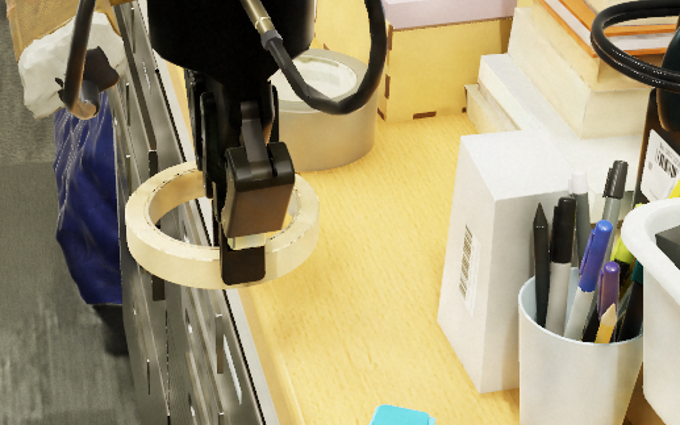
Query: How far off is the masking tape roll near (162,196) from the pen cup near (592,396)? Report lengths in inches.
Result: 9.8
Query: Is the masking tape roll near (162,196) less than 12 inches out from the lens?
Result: No
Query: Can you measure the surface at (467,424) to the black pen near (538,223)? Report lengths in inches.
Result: 4.7
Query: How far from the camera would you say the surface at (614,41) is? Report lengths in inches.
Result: 33.1
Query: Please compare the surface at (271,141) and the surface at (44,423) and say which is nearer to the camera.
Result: surface at (271,141)
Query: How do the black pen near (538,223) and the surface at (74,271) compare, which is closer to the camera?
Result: black pen near (538,223)
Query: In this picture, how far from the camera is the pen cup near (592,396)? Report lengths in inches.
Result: 26.8
